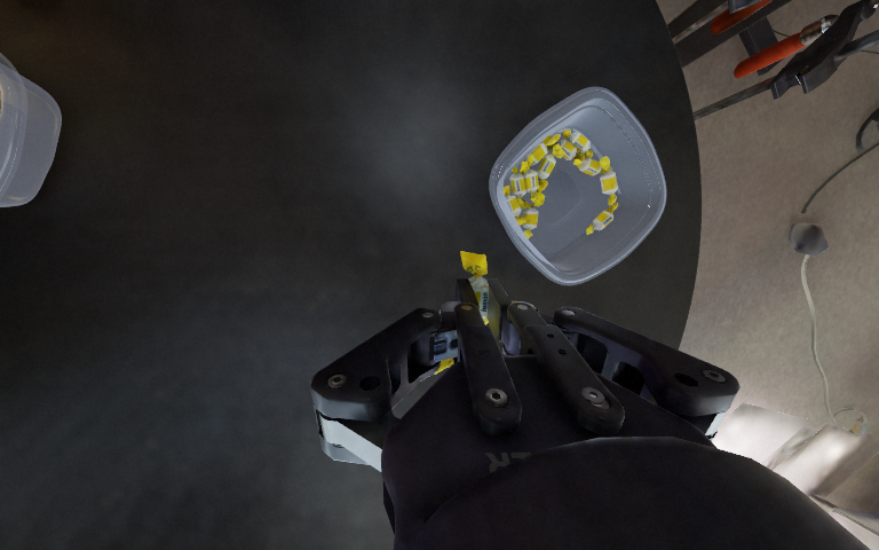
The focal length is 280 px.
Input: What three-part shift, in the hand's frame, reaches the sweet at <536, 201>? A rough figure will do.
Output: The sweet at <536, 201> is 10 cm right, 4 cm up and 18 cm forward.
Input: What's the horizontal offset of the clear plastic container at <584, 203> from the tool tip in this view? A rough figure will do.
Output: Maybe 16 cm right.
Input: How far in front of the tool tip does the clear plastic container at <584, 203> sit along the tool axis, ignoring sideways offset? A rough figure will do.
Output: Roughly 19 cm.
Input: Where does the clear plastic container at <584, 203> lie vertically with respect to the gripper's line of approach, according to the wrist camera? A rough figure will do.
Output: 3 cm up in the tool frame.
